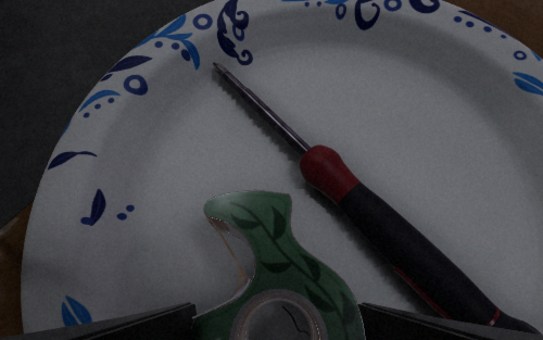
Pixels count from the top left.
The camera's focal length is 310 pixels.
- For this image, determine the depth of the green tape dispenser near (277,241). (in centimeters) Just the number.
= 10.1
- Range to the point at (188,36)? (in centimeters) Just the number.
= 16.7
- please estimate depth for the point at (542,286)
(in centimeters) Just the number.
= 12.8
